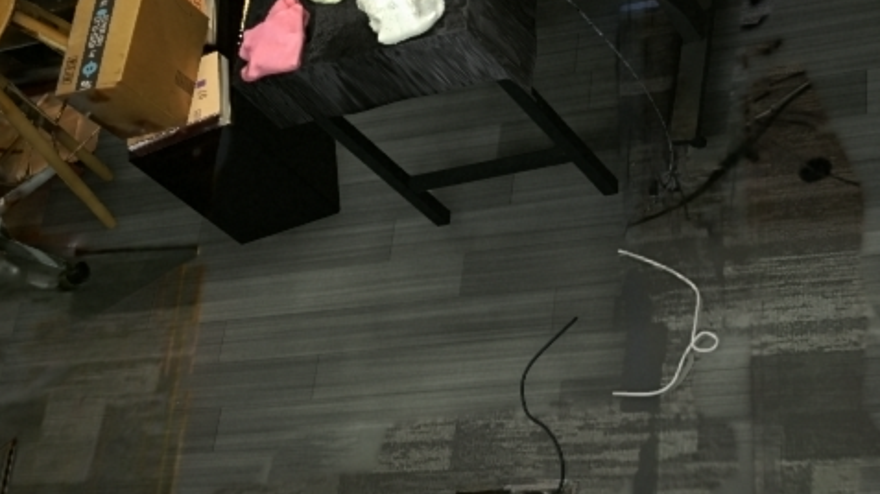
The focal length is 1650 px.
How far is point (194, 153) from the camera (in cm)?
426.9
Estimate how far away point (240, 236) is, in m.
4.634
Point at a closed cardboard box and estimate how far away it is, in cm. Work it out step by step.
Pixel: (152, 72)
Opposite edges: (68, 38), (199, 67)
Apparent size = √((199 - 68)² + (67 - 38)²) = 134 px
True size ≈ 32.8 cm
Depth = focal length · true size / apparent size = 1650 · 32.8 / 134 = 403.9 cm
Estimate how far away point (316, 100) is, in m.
3.750
